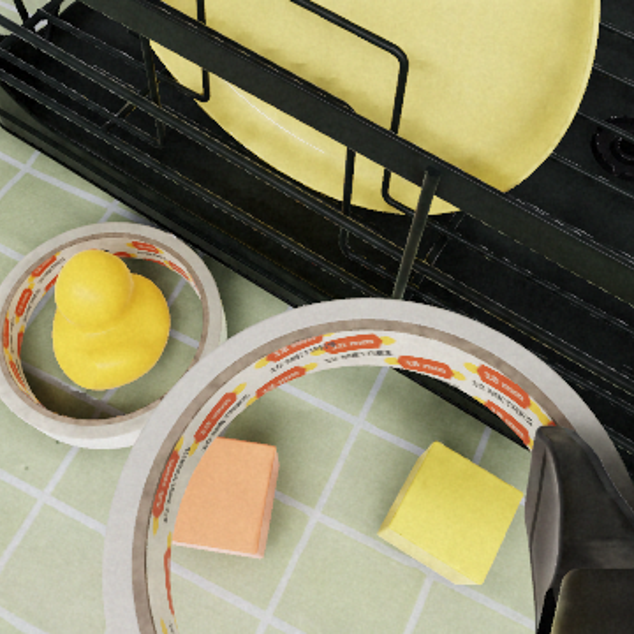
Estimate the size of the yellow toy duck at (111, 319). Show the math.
Actual size: about 5.2 cm
Edges: (111, 253), (111, 389)
Apparent size = 389 - 253 = 136 px
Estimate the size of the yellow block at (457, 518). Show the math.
Actual size: about 4.0 cm
Edges: (401, 486), (500, 544)
Apparent size = sqrt((500 - 401)^2 + (544 - 486)^2) = 115 px
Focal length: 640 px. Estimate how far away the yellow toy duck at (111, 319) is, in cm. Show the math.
Distance = focal length * actual size / apparent size = 640 * 5.2 / 136 = 24.5 cm
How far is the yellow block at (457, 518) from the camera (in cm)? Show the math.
Distance = focal length * actual size / apparent size = 640 * 4.0 / 115 = 22.3 cm
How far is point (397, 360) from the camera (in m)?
0.138
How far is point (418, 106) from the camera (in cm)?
23.9
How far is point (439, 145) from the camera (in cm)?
24.9
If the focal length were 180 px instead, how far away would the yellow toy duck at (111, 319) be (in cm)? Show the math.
Distance = focal length * actual size / apparent size = 180 * 5.2 / 136 = 6.9 cm
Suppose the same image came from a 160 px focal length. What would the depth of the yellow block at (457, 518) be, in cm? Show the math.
Distance = focal length * actual size / apparent size = 160 * 4.0 / 115 = 5.6 cm
